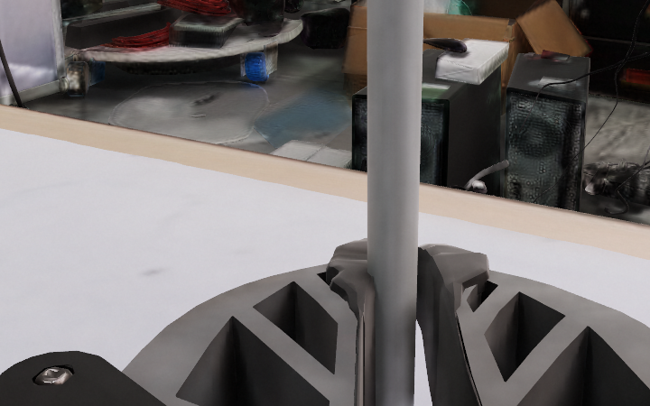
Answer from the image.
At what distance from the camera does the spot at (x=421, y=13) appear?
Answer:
Approximately 8.8cm.
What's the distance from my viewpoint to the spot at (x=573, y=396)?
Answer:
Estimated at 8.4cm.
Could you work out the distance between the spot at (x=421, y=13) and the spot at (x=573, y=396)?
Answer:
I get 3.9cm.
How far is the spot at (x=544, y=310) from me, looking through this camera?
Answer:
I'd estimate 9.1cm.
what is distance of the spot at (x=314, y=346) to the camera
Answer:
Estimated at 9.6cm.
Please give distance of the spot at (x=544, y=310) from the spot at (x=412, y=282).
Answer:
1.6cm
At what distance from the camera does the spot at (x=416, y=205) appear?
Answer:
Around 9.7cm.
